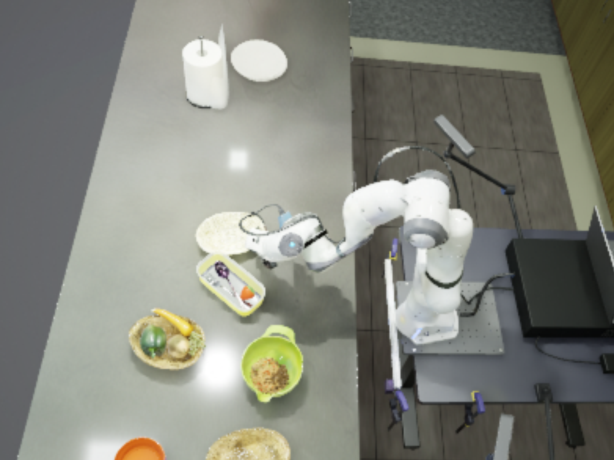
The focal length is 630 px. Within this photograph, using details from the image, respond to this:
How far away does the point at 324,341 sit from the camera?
2.043 metres

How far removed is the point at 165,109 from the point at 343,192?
2.554 ft

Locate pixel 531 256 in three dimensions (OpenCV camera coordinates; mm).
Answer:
(816, 97, 2273)

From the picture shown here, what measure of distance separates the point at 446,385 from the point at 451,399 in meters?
0.049

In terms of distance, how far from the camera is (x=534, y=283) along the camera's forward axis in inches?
87.10

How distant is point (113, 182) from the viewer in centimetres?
231.4

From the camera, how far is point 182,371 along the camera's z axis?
6.422 feet

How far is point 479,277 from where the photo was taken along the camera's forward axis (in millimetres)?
2316

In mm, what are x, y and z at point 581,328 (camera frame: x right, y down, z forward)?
(945, 340, 2138)

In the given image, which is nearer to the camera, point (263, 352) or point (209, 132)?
point (263, 352)

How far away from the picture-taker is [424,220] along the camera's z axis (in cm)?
156.8

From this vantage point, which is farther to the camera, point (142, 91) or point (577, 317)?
point (142, 91)

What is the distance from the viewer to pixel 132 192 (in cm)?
229.8

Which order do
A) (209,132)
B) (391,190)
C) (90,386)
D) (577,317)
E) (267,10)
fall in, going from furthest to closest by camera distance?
(267,10) > (209,132) > (577,317) > (90,386) > (391,190)

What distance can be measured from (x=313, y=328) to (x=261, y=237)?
378 mm

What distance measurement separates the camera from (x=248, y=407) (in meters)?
1.911

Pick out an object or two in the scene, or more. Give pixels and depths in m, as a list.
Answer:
- tan basket (263, 452): 1.836 m
- green bowl (281, 350): 1.986 m
- white plate (253, 63): 2.682 m
- white paper towel roll (209, 55): 2.388 m

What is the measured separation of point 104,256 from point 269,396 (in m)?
0.752
